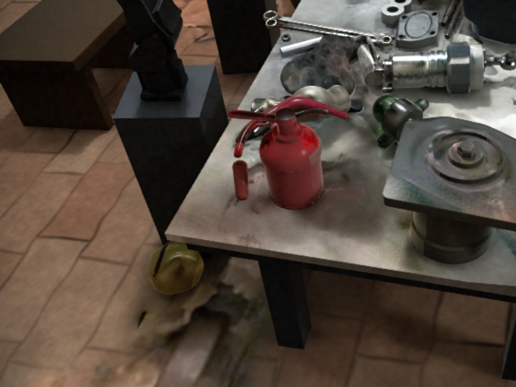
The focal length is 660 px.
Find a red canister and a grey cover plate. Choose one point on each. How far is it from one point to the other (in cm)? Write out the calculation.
Red canister: pixel (293, 178), depth ≈ 85.3 cm
Grey cover plate: pixel (419, 29), depth ≈ 114.6 cm
Difference in the image plane ≈ 32.9 cm
Depth difference = 114.6 - 85.3 = 29.3 cm
Distance = √(difference in the image plane² + depth difference²) = √(32.9² + 29.3²) = 44.1 cm
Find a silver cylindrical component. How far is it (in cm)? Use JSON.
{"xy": [439, 65], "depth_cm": 101.6}
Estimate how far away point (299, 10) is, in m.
1.243
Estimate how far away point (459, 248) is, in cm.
79.3
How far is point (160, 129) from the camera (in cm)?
106.7
